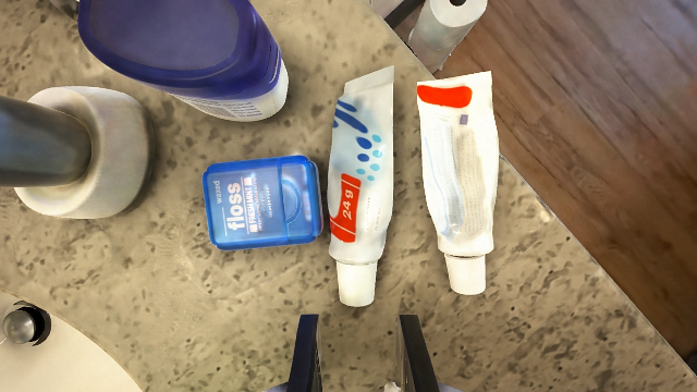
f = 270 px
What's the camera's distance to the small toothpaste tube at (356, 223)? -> About 11.8 centimeters
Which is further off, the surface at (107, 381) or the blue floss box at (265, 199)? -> The surface at (107, 381)
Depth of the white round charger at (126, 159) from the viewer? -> About 12.2 centimeters
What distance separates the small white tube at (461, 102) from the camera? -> About 12.8 centimeters
